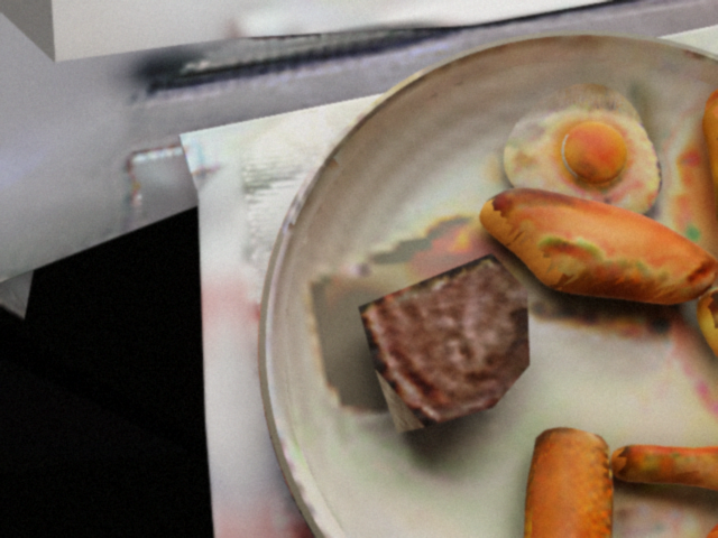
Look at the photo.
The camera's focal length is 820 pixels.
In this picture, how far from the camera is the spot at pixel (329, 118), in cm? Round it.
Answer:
28 cm
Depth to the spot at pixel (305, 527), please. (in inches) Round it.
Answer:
9 in
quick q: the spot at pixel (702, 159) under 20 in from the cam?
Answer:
yes
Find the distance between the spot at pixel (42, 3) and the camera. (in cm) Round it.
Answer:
41 cm
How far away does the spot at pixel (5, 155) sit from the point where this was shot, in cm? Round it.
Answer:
30 cm
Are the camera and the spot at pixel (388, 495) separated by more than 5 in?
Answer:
yes
